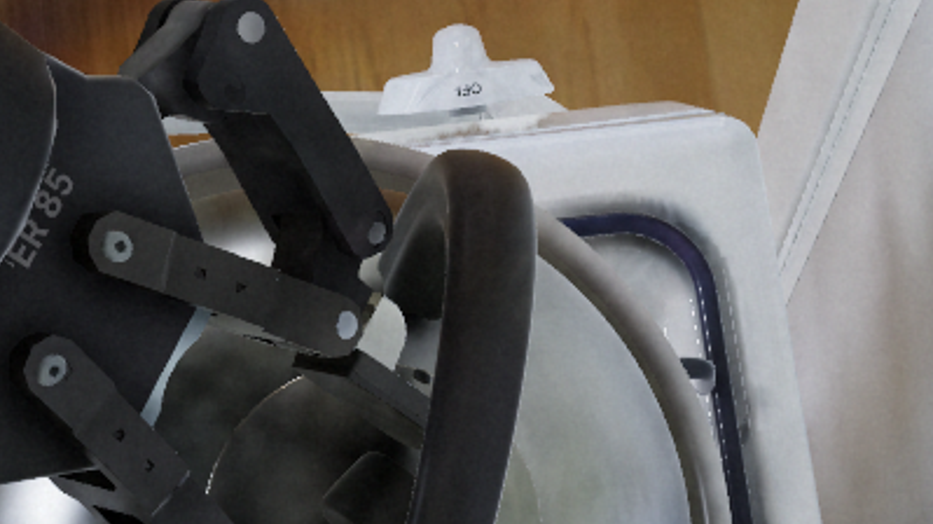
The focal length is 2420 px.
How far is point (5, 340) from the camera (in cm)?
42.9
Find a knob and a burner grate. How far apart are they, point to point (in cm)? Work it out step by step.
Knob: pixel (440, 87), depth ≈ 81.1 cm
Burner grate: pixel (730, 459), depth ≈ 74.8 cm
Difference in the image plane ≈ 15.3 cm
Depth difference = 81.1 - 74.8 = 6.3 cm
Distance = √(difference in the image plane² + depth difference²) = √(15.3² + 6.3²) = 16.5 cm
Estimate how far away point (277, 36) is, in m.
0.457
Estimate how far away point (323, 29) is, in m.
1.765
